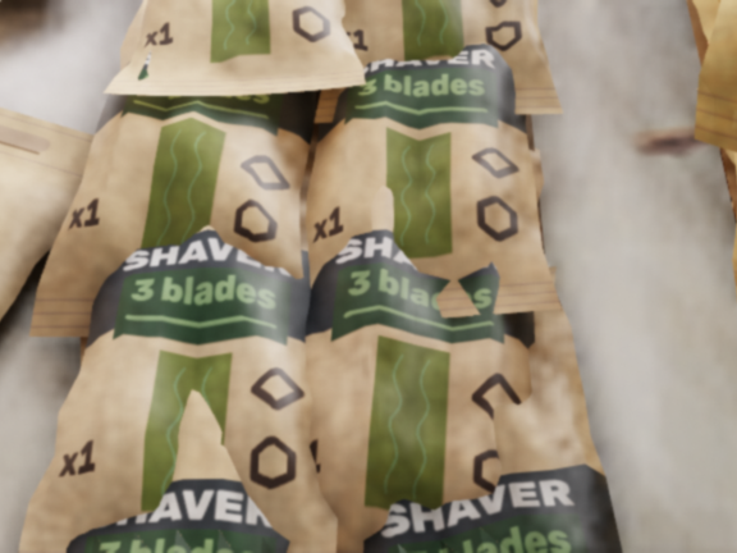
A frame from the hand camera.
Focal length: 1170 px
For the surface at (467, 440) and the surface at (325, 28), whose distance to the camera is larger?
the surface at (325, 28)
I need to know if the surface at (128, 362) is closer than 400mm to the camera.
yep
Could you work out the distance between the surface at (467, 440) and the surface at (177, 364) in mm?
68mm
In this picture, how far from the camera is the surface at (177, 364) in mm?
267mm
